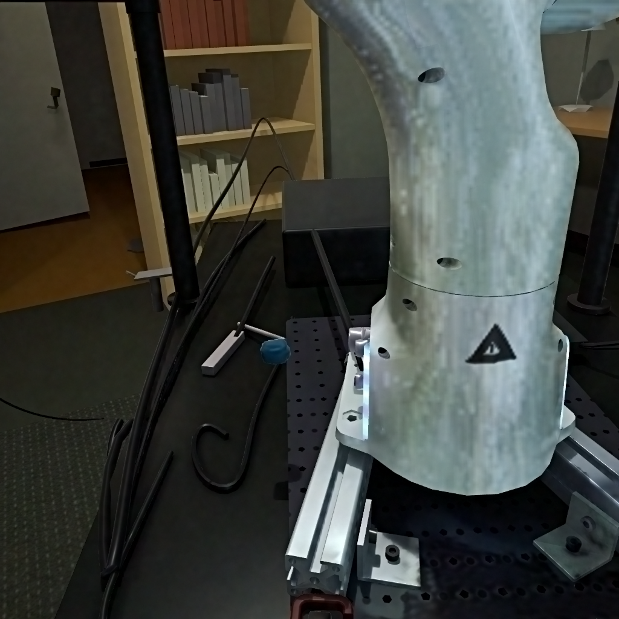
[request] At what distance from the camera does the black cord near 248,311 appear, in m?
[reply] 0.750 metres
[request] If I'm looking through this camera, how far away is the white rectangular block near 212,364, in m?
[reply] 0.636 metres
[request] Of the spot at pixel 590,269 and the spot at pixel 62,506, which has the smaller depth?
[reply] the spot at pixel 590,269
